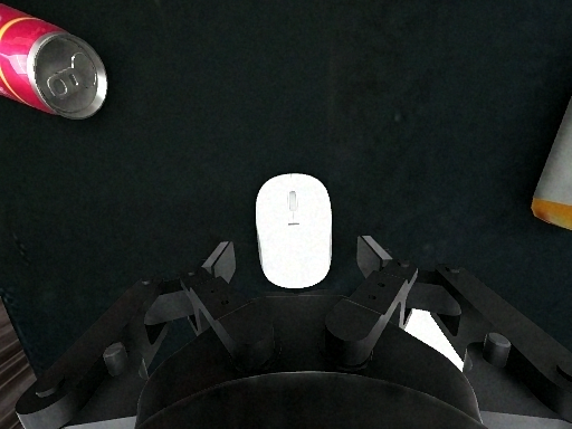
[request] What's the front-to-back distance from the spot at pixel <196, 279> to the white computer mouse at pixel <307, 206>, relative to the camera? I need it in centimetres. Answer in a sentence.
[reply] Compared with the spot at pixel <196, 279>, the white computer mouse at pixel <307, 206> is farther from the lens by 5.9cm.
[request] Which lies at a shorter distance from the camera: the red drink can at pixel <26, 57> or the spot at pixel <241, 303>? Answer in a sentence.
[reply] Out of the red drink can at pixel <26, 57> and the spot at pixel <241, 303>, closest to the camera is the spot at pixel <241, 303>.
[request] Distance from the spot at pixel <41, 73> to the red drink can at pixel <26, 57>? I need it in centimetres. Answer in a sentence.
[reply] A string stretched from the red drink can at pixel <26, 57> to the spot at pixel <41, 73> would measure 0.8cm.
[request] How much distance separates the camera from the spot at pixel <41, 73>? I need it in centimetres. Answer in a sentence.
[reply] The camera sees the spot at pixel <41, 73> at a depth of 12.3cm.
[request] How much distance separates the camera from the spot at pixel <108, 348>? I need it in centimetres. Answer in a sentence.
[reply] The camera sees the spot at pixel <108, 348> at a depth of 6.4cm.
